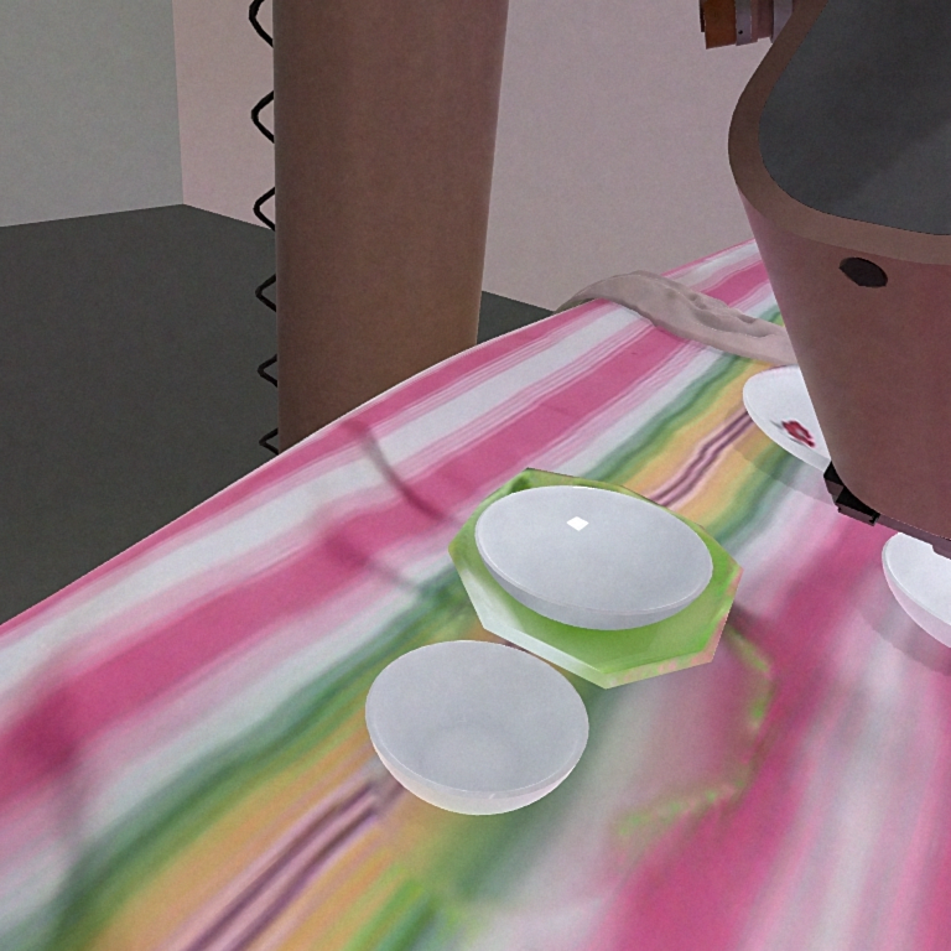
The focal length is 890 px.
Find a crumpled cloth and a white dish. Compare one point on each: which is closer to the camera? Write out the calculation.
Crumpled cloth: pixel (726, 332), depth ≈ 55.3 cm
White dish: pixel (482, 697), depth ≈ 24.8 cm
Comparison: 24.8 < 55.3
Closer to the camera: white dish
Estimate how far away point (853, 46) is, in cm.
10.7
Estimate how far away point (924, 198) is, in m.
0.094
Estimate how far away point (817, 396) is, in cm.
13.8
